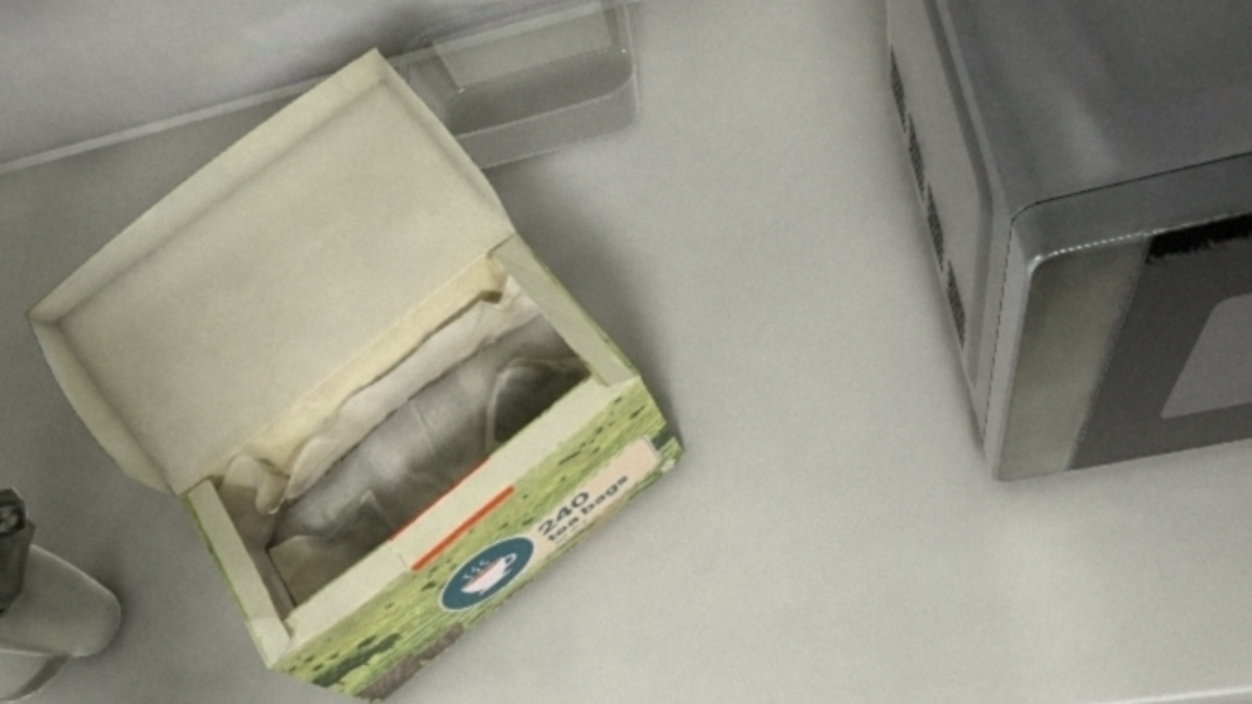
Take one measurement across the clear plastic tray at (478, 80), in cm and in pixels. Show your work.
Physical span ~ 11.1 cm
Opposite edges: (508, 5), (546, 151)
Span in the image = sqrt((546 - 508)**2 + (151 - 5)**2) = 151 px
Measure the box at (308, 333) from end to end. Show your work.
Physical span ~ 31.3 cm
Opposite edges: (187, 178), (512, 596)
Span in the image = sqrt((512 - 187)**2 + (596 - 178)**2) = 529 px
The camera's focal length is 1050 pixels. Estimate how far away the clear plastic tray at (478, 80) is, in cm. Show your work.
Depth = focal length * physical span / span in the image = 1050 * 11.1 / 151 = 77.2 cm
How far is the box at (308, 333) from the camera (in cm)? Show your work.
Depth = focal length * physical span / span in the image = 1050 * 31.3 / 529 = 62.1 cm
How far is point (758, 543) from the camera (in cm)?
63.7
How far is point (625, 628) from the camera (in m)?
0.639
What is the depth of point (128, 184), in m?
0.901
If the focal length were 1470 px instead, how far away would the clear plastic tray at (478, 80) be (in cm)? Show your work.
Depth = focal length * physical span / span in the image = 1470 * 11.1 / 151 = 108.1 cm
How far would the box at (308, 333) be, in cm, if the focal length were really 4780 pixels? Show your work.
Depth = focal length * physical span / span in the image = 4780 * 31.3 / 529 = 282.8 cm
